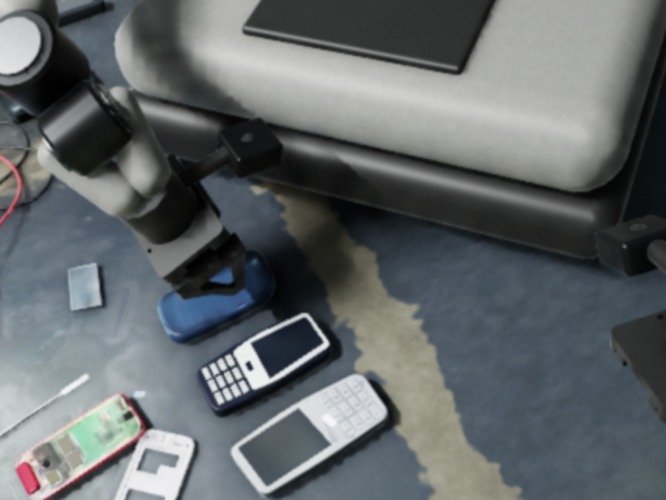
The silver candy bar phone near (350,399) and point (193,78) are 31 cm apart.
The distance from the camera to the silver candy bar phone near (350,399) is 77 cm.
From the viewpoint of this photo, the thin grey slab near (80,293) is 87 cm away.
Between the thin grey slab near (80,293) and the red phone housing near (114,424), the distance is 15 cm.
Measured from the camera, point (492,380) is 78 cm away.
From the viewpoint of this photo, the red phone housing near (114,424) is 78 cm away.
